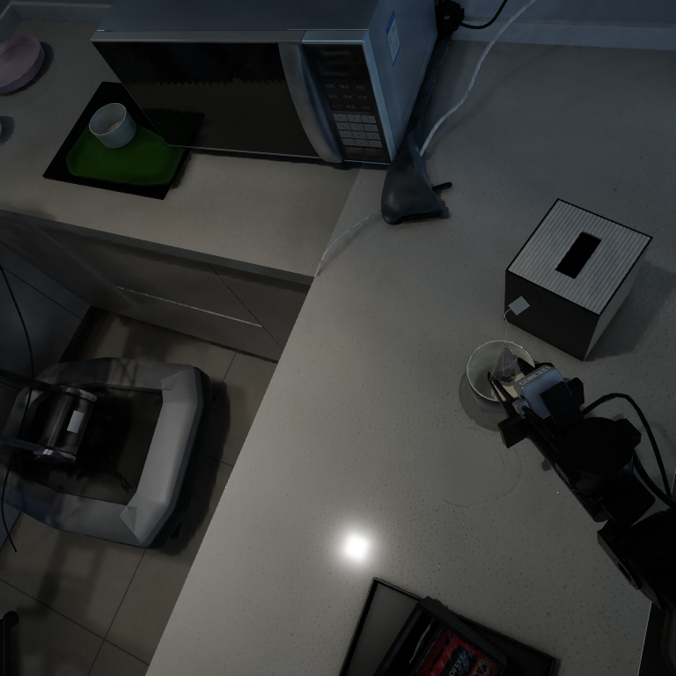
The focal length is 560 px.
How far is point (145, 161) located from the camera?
47.44 inches

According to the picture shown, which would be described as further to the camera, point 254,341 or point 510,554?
point 254,341

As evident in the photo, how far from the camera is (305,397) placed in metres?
0.914

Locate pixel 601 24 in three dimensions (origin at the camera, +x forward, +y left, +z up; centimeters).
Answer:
(101.1, -47.3, 56.3)

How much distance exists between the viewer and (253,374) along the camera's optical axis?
6.325 feet

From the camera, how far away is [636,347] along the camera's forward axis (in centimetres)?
81.4

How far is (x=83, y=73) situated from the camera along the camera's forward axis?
1426 millimetres

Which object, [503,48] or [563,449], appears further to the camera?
[503,48]

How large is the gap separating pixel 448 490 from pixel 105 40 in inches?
36.19

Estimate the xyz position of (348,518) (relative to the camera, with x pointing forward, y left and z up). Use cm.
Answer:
(82.0, -1.5, -26.2)

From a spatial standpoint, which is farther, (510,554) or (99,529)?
(99,529)

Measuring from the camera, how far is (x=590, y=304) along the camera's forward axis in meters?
0.698

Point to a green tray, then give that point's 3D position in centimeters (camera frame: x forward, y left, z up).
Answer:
(157, 161), at (119.5, 38.2, 37.4)

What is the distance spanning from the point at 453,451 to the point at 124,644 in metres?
1.386

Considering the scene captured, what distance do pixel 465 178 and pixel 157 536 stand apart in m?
1.241

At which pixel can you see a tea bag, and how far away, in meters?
[510, 366], 0.690 meters

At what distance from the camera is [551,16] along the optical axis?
1.041 meters

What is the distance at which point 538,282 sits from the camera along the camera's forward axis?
2.385 ft

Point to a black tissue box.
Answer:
(561,329)

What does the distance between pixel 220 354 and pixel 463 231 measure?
1232 millimetres
